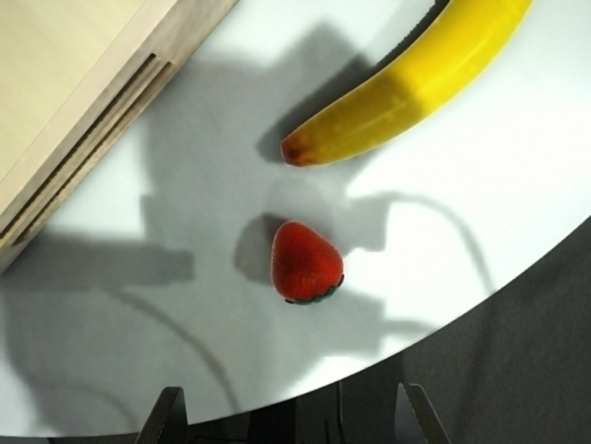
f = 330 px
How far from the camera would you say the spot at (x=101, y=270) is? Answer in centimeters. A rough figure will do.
Maybe 22 cm.
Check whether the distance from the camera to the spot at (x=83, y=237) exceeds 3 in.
Yes.
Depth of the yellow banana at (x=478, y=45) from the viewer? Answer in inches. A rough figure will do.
It's about 6 in away.
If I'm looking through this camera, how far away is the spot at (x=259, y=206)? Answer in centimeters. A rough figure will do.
It's 21 cm away.
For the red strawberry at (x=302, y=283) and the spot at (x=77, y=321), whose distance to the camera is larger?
Farther: the spot at (x=77, y=321)
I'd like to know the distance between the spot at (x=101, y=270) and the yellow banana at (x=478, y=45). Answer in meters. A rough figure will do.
Roughly 0.26 m in a straight line.
